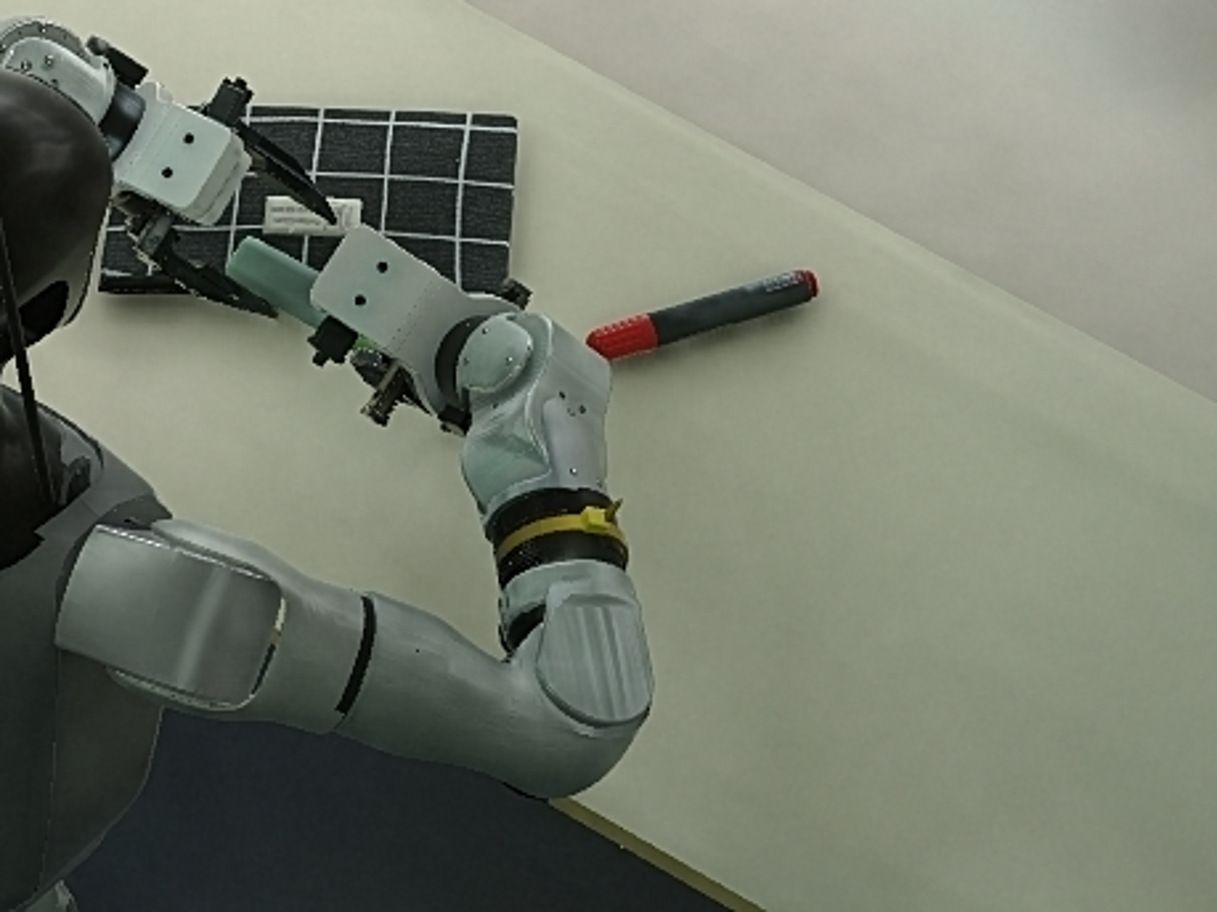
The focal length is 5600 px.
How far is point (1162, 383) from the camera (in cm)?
292.2
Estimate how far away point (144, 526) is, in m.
2.533
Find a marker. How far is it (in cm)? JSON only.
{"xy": [772, 292], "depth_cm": 293.8}
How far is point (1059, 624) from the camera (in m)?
2.834
